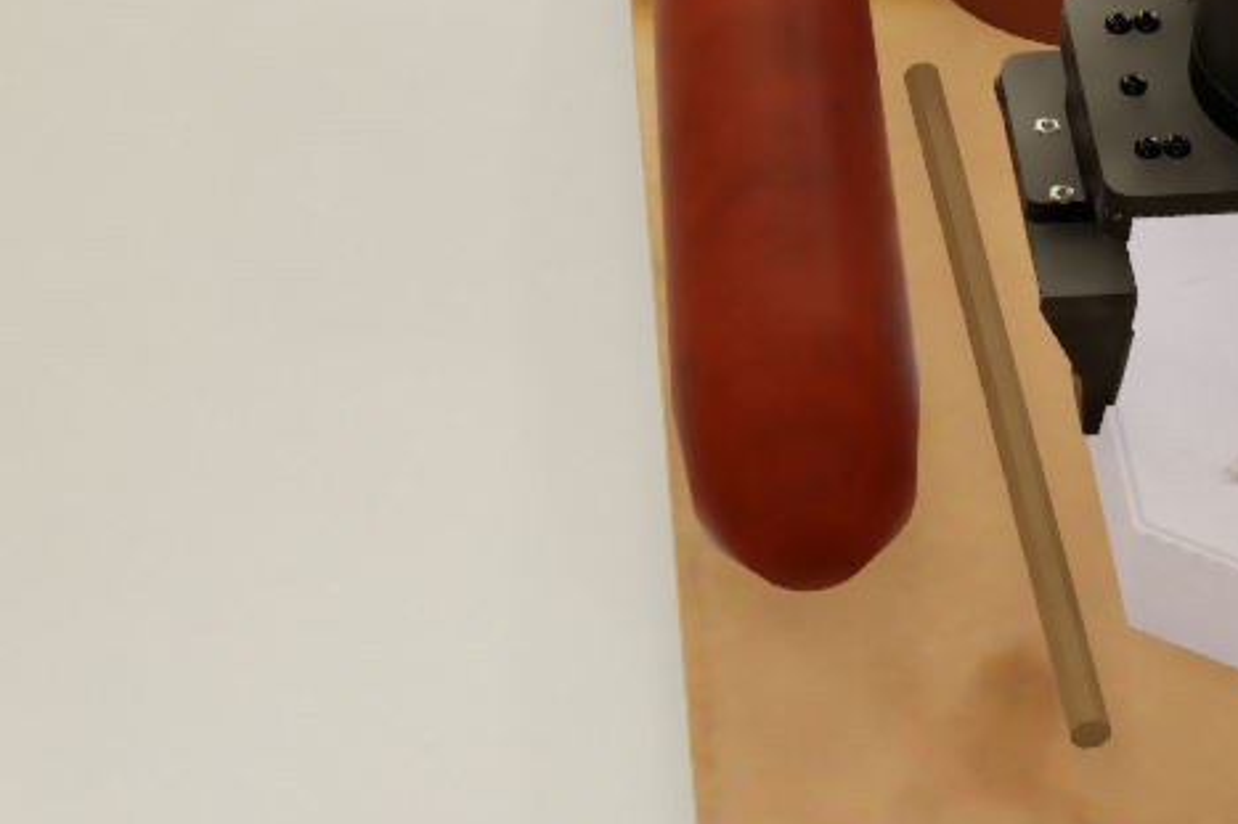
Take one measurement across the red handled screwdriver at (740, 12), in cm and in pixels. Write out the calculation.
True size ≈ 5.2 cm
Edge pixels: (652, 17), (869, 6)
Apparent size = √((869 − 652)² + (17 − 6)²) = 217 px
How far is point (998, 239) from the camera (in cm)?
103.2
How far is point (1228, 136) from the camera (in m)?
0.89
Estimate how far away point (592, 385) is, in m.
1.01
